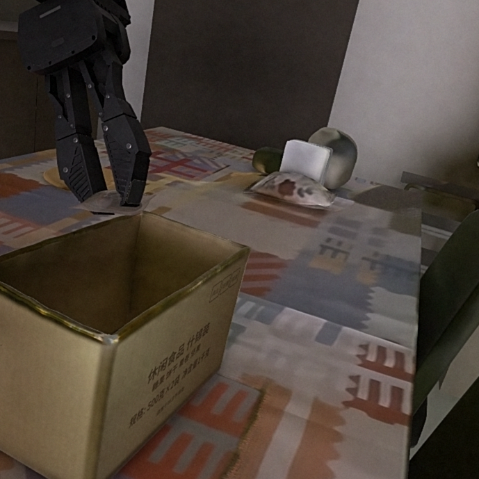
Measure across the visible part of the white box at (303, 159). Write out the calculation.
Real span ~ 11.9 cm
Endpoints: (283, 154), (328, 167)
Span in pixels = sqrt((328 - 283)**2 + (167 - 154)**2) = 47 px
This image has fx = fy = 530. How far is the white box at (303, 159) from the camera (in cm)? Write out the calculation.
Depth = focal length * real span / span in pixels = 530 * 11.9 / 47 = 134.2 cm
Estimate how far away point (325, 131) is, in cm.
147.6
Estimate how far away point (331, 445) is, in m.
0.53
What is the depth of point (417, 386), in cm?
95.4
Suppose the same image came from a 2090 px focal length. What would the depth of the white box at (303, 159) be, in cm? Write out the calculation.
Depth = focal length * real span / span in pixels = 2090 * 11.9 / 47 = 529.2 cm
